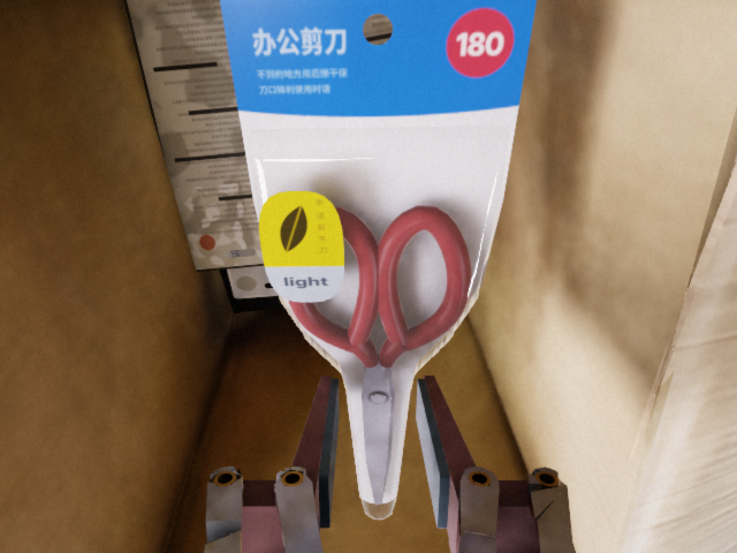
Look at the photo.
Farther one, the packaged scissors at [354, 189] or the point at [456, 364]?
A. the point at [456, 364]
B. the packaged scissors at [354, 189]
A

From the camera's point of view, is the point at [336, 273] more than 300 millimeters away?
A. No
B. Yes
A

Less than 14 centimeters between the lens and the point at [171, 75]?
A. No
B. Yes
A

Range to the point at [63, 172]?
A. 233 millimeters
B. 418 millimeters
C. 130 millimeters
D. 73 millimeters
A

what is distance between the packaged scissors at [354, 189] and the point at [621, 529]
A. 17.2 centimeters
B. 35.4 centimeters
A

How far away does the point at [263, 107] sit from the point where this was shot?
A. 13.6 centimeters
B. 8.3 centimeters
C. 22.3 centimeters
A

